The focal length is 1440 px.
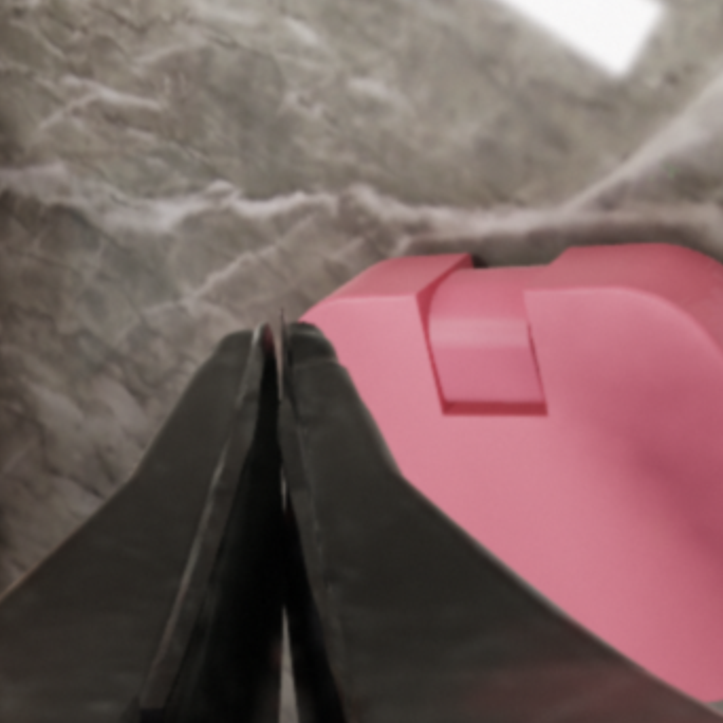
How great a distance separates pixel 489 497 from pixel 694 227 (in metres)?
0.044

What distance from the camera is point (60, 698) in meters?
0.071

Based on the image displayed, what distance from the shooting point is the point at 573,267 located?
18.0 cm

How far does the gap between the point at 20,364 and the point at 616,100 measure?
0.406 feet

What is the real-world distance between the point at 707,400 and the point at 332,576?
0.298 ft

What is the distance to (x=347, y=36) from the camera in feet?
0.636

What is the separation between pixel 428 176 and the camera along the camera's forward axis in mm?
197

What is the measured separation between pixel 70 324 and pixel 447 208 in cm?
7.8

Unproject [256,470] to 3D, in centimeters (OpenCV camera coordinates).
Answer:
(-0.9, 0.9, 12.2)

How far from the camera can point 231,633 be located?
10.1cm

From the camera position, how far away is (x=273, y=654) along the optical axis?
0.126 m

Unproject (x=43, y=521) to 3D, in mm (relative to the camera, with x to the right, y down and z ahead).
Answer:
(-59, 29, 268)

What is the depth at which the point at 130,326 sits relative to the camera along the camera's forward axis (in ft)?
0.777

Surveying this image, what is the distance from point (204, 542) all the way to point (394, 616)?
1.5cm

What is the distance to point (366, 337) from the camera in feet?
0.628

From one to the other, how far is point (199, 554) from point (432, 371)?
0.330 ft

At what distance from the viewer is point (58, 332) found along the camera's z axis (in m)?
0.246

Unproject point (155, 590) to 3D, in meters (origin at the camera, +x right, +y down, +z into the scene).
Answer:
(-0.012, 0.013, 0.086)
